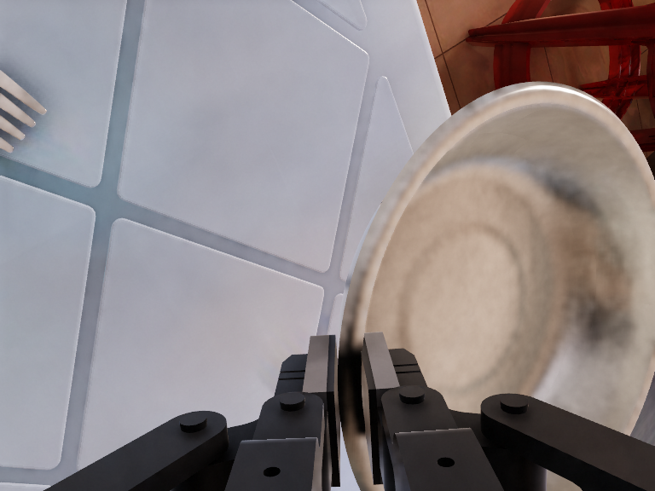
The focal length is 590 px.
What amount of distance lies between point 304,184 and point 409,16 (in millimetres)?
96

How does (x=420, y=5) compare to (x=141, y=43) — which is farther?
(x=420, y=5)

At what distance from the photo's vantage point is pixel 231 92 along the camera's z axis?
0.240m

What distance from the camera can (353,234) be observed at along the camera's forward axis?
0.289 m

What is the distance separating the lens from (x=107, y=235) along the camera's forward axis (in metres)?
0.225

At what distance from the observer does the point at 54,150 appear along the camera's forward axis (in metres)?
0.208

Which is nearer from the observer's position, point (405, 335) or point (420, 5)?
point (405, 335)

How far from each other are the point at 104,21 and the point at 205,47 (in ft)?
0.124

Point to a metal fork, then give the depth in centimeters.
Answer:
[22,97], 18.8 centimeters

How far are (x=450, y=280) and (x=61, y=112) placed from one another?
5.77 inches

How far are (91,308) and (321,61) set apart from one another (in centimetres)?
14.0

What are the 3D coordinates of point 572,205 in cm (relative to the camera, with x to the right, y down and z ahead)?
(9.1, -1.5, 21.9)

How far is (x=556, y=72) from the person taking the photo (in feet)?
4.792

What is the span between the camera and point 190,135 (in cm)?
23.4

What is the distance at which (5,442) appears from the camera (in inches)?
8.63

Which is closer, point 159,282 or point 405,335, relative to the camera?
point 405,335

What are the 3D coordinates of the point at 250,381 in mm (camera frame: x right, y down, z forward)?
(-36, 63, 274)

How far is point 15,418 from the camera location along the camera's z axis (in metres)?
0.219
